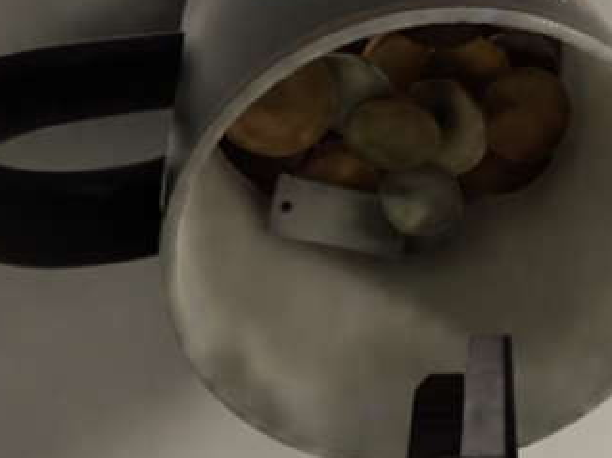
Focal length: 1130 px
Please tell me the depth of point (609, 179) as seen from the camera. Answer in m. Leave out the unit.
Answer: 0.220
Between the grey tag at (365, 223) and the coin at (455, 125), how far is it? Answer in m. Leave out the unit.
Answer: 0.030
Give the depth of the coin at (455, 125) relative to the camera. Answer in m. Leave out the unit.
Answer: 0.236
